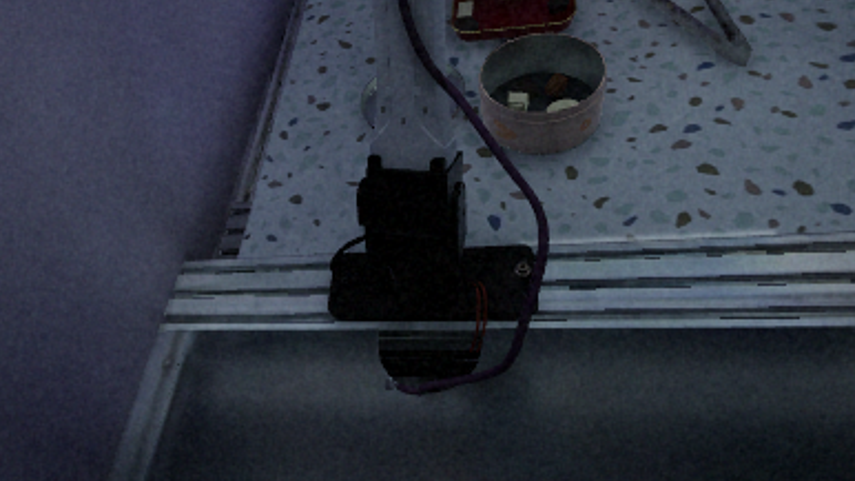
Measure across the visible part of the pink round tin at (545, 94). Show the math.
True size ≈ 12.6 cm
Edges: (481, 94), (604, 94)
Apparent size = 604 − 481 = 123 px
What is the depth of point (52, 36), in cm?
46.4
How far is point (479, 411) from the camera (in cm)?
44.7
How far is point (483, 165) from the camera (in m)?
0.61
